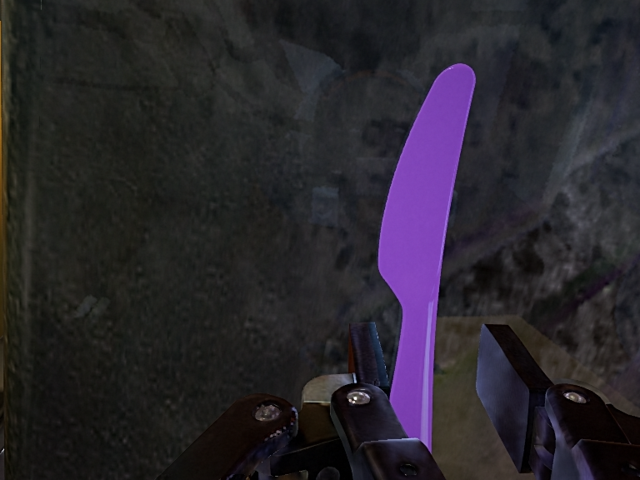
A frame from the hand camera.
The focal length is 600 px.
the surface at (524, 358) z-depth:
0.144 metres
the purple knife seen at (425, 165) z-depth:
0.193 metres
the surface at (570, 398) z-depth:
0.122 metres
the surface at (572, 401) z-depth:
0.121 metres
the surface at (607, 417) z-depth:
0.115 metres
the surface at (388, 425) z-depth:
0.111 metres
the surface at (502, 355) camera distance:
0.148 metres
